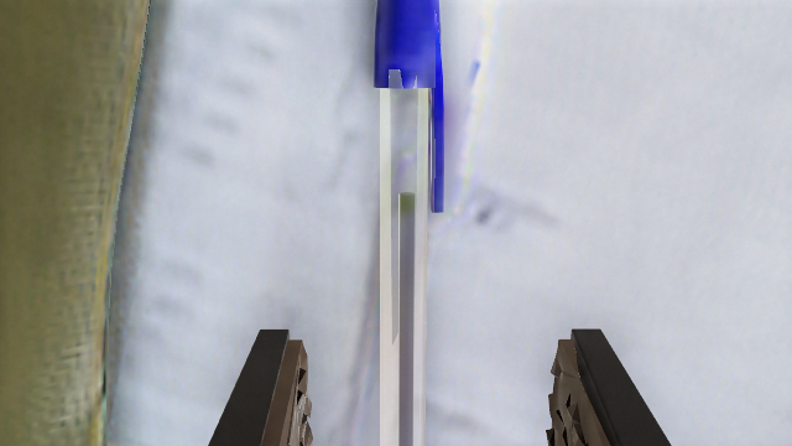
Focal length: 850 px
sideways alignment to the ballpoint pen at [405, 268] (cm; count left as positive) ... 0.3
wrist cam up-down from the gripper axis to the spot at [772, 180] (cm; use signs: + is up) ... 2.3
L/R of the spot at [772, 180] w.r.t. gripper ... right
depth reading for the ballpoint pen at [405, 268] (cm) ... 14.2
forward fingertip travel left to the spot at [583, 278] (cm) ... 3.3
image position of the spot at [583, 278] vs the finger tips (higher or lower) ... higher
